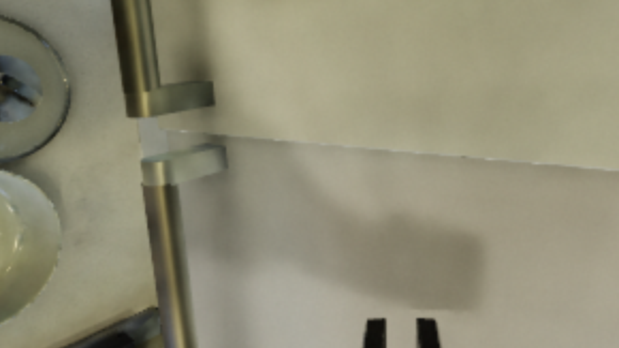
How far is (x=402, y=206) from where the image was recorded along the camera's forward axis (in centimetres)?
20.3

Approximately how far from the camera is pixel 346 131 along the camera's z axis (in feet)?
0.679

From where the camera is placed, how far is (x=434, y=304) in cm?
20.4

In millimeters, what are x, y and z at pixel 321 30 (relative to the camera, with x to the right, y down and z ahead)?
(6, -53, 204)

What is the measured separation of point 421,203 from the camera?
197 millimetres

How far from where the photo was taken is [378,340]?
16.2 centimetres

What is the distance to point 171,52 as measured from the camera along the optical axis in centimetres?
26.3

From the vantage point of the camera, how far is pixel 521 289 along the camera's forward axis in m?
0.179

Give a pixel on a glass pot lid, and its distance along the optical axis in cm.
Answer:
(18, 103), 69.6 cm

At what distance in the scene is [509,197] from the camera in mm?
174

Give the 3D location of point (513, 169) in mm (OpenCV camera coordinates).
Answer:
(67, -1, 171)
